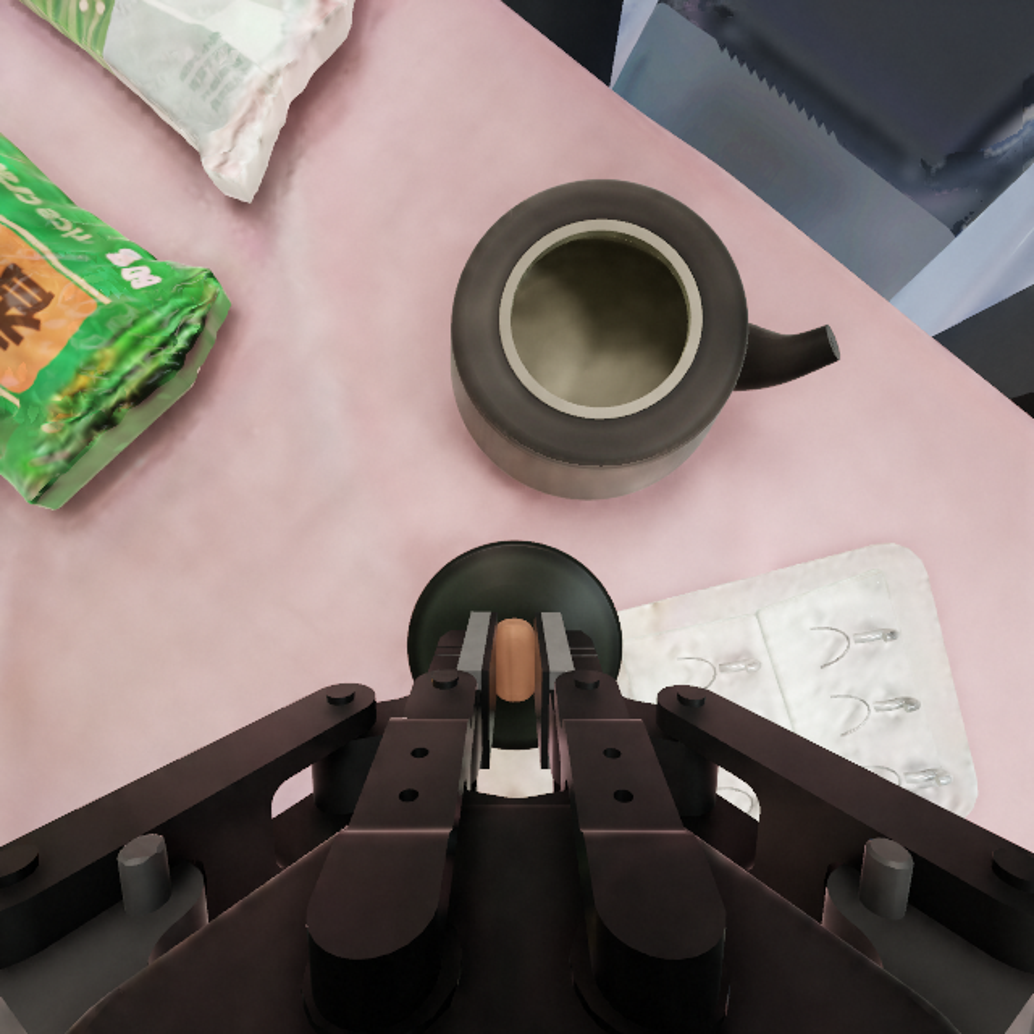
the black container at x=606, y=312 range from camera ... 22 cm.
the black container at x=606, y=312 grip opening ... 9 cm.
